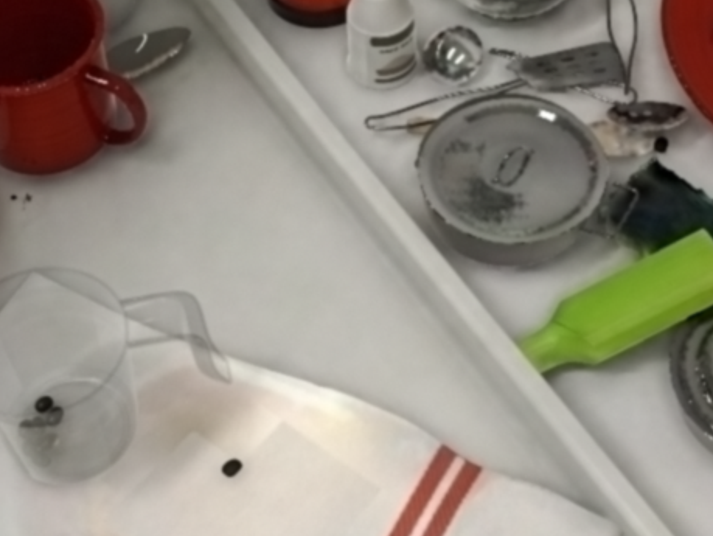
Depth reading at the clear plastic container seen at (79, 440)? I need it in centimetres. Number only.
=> 76.3
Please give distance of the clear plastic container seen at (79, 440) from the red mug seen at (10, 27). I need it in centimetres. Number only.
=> 28.4
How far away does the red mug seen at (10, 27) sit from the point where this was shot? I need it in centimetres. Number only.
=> 93.2
